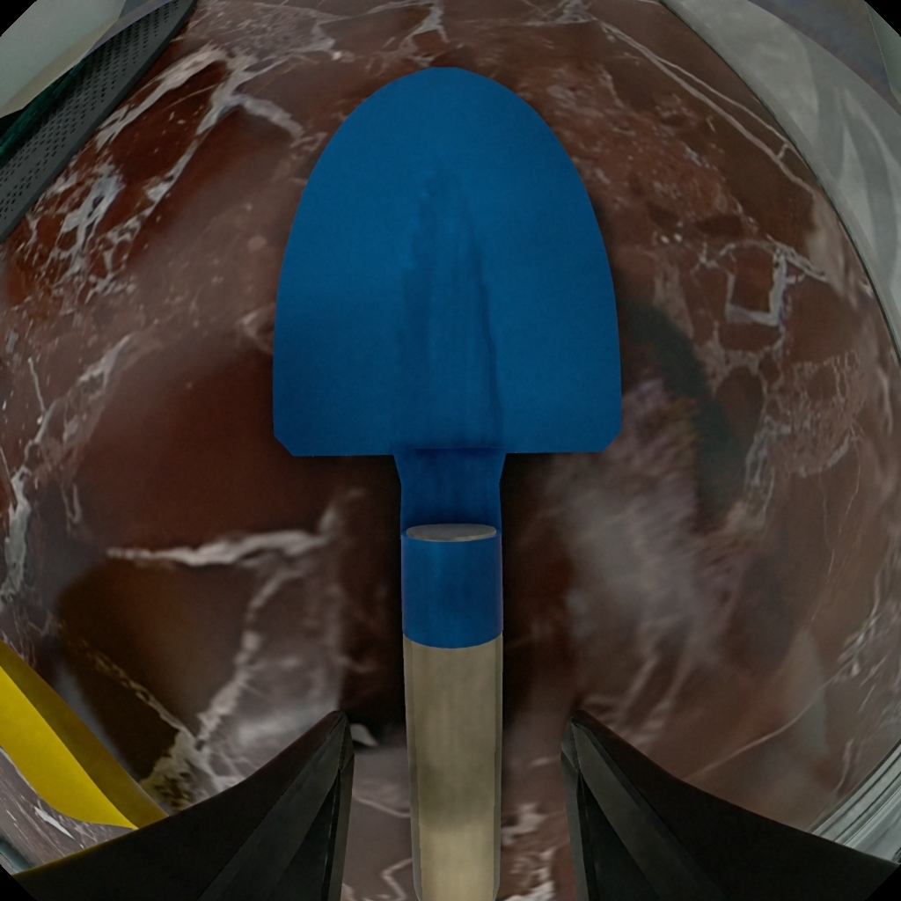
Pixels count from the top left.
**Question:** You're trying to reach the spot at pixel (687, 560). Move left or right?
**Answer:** Right, no doubt.

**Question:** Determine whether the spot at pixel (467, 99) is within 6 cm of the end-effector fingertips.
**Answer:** No.

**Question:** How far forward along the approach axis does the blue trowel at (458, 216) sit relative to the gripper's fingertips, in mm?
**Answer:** 15 mm ahead.

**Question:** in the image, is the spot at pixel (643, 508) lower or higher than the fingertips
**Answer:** The spot at pixel (643, 508) is higher in the image.

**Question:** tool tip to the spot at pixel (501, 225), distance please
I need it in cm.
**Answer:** The fingertips are 10.4 cm from the spot at pixel (501, 225).

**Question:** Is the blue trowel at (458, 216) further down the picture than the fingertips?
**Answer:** No.

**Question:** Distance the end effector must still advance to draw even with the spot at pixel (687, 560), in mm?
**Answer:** Something like 10 mm.

